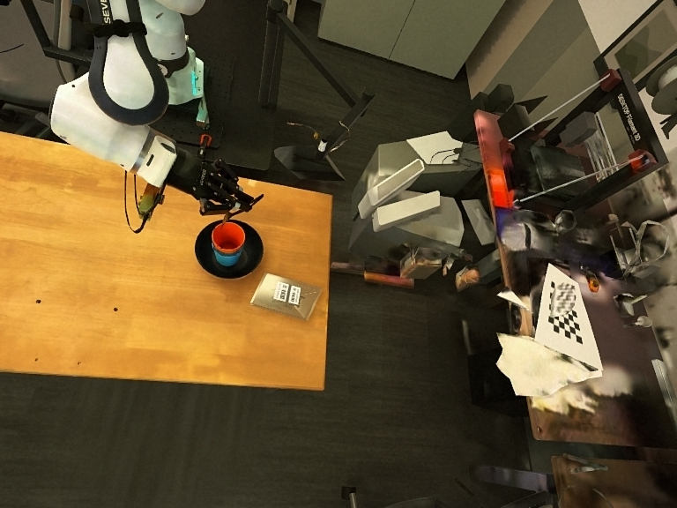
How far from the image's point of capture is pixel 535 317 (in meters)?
1.20

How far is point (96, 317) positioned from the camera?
2.803 ft

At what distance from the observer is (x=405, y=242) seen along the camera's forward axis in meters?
1.78

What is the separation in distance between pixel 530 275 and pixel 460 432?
0.92m

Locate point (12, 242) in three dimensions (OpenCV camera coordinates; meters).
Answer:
(-0.777, -0.028, 0.872)

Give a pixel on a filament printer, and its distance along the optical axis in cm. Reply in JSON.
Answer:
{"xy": [531, 169], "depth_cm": 142.0}

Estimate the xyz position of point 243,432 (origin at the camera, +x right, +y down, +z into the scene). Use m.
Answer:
(-0.386, 0.728, 1.490)

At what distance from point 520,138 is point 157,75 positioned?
141.4 cm

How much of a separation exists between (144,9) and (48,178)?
19.47 inches

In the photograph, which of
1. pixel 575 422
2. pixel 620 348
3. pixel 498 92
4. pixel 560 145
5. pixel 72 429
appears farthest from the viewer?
pixel 498 92

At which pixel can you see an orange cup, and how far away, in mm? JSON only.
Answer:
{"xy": [225, 243], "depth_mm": 970}

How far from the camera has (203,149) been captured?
108.1 centimetres

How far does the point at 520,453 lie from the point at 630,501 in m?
0.80

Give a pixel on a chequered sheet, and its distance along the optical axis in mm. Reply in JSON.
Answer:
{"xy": [559, 291], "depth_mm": 1237}

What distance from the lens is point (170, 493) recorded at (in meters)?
1.34

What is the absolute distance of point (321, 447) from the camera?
1547mm

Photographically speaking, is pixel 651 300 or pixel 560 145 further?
pixel 560 145

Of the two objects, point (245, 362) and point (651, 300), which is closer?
point (245, 362)

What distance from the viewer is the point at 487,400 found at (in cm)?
171.3

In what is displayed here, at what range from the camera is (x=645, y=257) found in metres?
1.27

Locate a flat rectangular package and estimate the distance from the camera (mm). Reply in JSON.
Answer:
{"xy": [272, 287], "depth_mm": 983}
